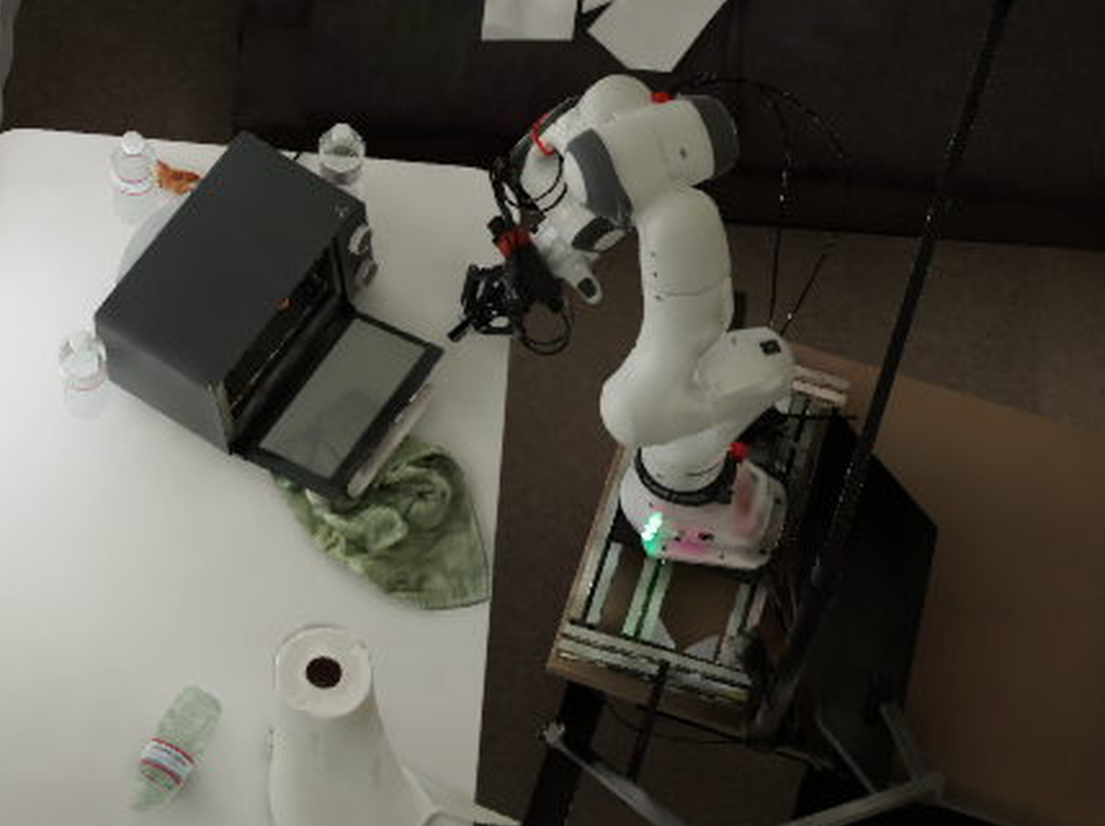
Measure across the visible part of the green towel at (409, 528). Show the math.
Actual size ≈ 21.4 cm
Edges: (325, 551), (476, 510)
Size in pixels = √((476 − 325)² + (551 − 510)²) = 156 px
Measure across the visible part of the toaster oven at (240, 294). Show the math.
Actual size ≈ 46.7 cm
Edges: (137, 229), (424, 409)
Size in pixels = √((424 − 137)² + (409 − 229)²) = 339 px
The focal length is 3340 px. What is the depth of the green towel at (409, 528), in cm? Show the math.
Distance from the camera = focal length × actual size ÷ size in pixels = 3340 × 21.4 ÷ 156 = 458.2 cm
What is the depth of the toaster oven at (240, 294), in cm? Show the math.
Distance from the camera = focal length × actual size ÷ size in pixels = 3340 × 46.7 ÷ 339 = 460.1 cm
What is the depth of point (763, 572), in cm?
450.2
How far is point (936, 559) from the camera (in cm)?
455.6
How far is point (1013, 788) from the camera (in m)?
4.40
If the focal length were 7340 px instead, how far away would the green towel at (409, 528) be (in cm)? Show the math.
Distance from the camera = focal length × actual size ÷ size in pixels = 7340 × 21.4 ÷ 156 = 1006.9 cm
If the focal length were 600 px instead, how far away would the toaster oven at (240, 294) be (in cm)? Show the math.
Distance from the camera = focal length × actual size ÷ size in pixels = 600 × 46.7 ÷ 339 = 82.7 cm
